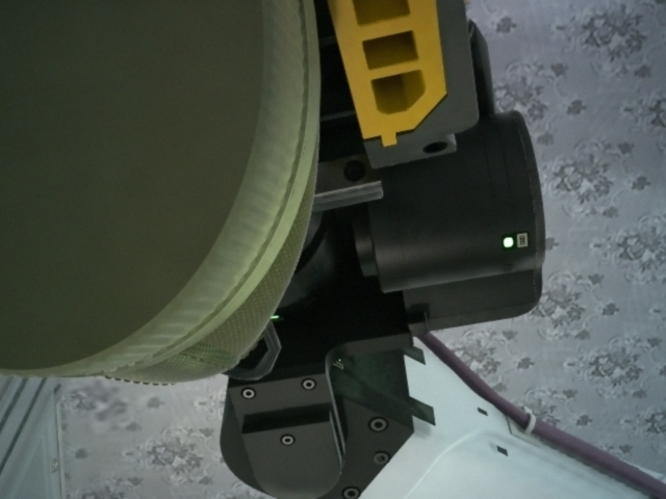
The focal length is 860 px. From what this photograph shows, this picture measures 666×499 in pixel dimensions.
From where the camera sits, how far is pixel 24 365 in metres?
0.124

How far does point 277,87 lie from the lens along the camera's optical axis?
0.415 ft

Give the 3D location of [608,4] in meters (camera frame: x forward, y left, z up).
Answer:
(0.631, -0.201, 0.179)

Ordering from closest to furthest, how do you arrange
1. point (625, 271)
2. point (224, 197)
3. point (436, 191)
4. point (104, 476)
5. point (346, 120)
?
1. point (224, 197)
2. point (346, 120)
3. point (436, 191)
4. point (625, 271)
5. point (104, 476)

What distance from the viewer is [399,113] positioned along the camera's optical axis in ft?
0.602

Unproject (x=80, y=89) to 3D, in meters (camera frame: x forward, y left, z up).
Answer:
(0.127, 0.037, 0.023)

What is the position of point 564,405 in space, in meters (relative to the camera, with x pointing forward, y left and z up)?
(0.781, -0.210, -0.142)

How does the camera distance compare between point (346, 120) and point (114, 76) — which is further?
point (346, 120)

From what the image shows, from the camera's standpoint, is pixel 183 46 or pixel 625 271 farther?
pixel 625 271

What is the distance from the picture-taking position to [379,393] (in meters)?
0.329

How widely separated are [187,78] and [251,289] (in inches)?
1.53

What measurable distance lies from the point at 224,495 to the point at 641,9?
1.806 ft

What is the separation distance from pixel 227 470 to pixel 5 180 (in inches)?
27.68

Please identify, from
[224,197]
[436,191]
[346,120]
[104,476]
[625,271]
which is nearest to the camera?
[224,197]

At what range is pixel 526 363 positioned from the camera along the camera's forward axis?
76.0 cm

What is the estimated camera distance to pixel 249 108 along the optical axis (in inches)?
4.85

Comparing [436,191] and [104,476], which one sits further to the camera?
[104,476]

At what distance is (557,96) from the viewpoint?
65.8cm

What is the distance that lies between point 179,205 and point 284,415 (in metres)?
0.195

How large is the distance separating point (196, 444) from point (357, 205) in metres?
0.539

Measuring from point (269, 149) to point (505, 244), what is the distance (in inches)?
6.85

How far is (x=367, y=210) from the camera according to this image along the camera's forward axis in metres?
0.285

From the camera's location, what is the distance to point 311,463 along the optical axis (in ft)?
1.021
